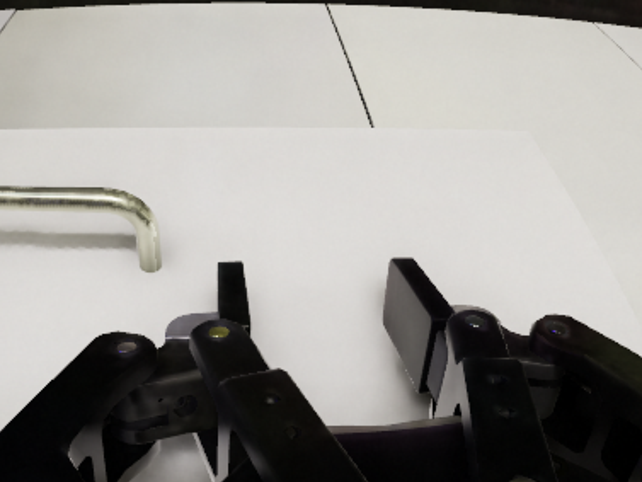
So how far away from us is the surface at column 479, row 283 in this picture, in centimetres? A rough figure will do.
19
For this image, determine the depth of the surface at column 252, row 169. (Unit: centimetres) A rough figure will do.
22
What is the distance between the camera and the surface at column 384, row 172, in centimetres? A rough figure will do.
23
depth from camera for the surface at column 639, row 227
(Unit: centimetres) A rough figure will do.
49
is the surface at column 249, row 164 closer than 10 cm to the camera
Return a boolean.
False
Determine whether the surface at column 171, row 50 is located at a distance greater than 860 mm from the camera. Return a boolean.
False
